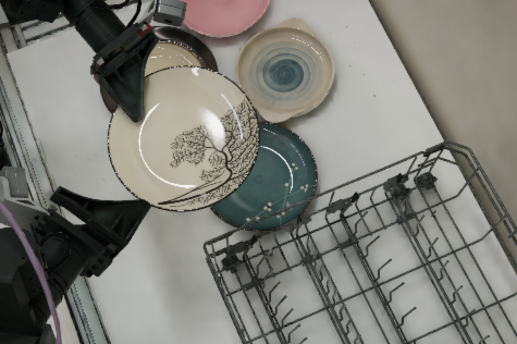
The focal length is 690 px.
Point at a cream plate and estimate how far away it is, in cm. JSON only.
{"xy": [169, 162], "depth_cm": 96.7}
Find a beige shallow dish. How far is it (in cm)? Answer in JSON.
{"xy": [287, 53], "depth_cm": 132.5}
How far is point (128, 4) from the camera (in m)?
1.400
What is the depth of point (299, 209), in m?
1.226
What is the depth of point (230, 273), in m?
1.224
